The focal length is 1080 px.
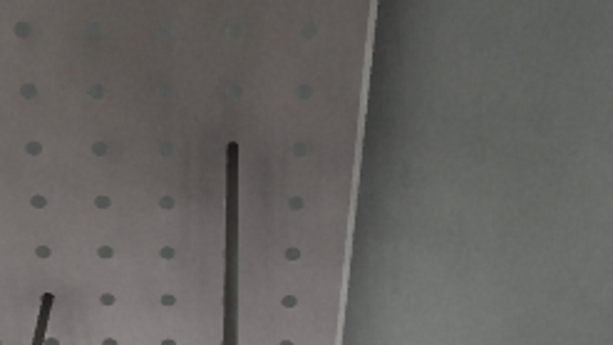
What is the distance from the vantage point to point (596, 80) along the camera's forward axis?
6.77 inches

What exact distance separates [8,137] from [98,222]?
0.78 inches

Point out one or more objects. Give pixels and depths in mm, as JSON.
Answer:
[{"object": "steel pin", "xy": [229, 284], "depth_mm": 133}]

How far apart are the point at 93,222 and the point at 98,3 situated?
0.122 ft

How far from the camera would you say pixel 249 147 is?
6.32 inches

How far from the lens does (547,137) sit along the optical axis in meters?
0.177

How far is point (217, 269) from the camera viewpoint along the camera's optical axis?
173 mm

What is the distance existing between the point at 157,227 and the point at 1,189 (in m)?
0.025

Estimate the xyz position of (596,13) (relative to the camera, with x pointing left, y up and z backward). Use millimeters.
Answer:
(-43, 24, -166)

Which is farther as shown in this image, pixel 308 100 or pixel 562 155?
pixel 562 155

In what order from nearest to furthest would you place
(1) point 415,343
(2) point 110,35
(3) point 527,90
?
(2) point 110,35, (3) point 527,90, (1) point 415,343

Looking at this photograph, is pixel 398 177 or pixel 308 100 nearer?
pixel 308 100

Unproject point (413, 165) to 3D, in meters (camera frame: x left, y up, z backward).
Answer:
(-0.017, 0.001, -0.179)

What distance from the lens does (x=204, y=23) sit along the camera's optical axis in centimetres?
14.9

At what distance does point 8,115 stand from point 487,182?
7.8 cm

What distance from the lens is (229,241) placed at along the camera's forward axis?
0.461 feet

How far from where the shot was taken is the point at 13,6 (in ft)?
0.479

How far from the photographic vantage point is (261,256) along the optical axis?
0.172 meters
